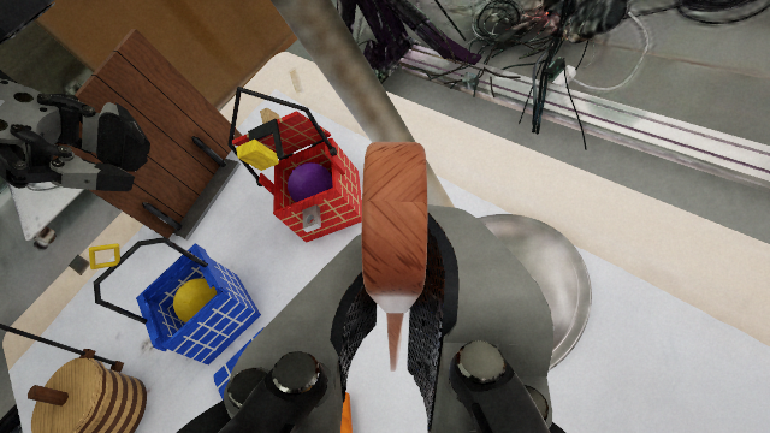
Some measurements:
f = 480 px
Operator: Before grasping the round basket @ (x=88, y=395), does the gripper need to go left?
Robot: Yes
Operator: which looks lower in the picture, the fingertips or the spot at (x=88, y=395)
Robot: The spot at (x=88, y=395) is lower in the picture.
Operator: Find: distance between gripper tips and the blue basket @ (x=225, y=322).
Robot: Distance from the fingertips to the blue basket @ (x=225, y=322): 381 mm.
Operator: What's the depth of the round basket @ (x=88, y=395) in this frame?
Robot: From the look of it, the round basket @ (x=88, y=395) is 442 mm from the camera.
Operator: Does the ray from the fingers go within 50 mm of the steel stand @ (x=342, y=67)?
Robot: Yes
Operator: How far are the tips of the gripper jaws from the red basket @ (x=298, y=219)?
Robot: The straight-line distance between the gripper tips and the red basket @ (x=298, y=219) is 359 mm.
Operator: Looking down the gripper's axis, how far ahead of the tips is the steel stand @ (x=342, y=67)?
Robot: Along the gripper's pointing direction, the steel stand @ (x=342, y=67) lies ahead of the fingertips by 89 mm.
